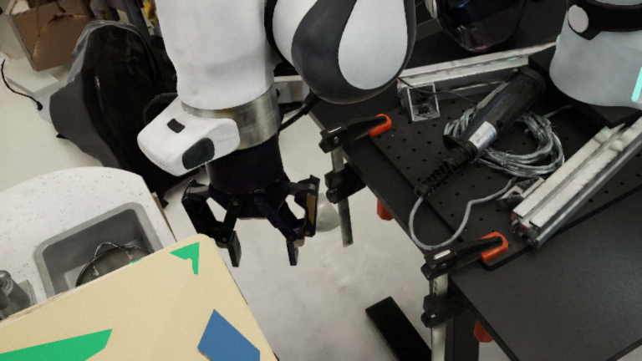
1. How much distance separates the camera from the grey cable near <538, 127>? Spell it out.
Ninety-four centimetres.
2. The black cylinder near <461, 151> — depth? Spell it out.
Ninety-one centimetres.
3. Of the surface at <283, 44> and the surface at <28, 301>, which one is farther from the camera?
The surface at <28, 301>.
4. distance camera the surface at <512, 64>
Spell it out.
One hundred one centimetres.
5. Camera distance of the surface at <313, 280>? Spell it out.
One hundred seventy-three centimetres.
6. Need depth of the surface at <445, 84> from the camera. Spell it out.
One hundred two centimetres.
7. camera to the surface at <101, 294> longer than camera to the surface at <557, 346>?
No.
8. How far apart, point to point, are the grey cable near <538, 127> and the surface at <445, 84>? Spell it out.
Fifteen centimetres.
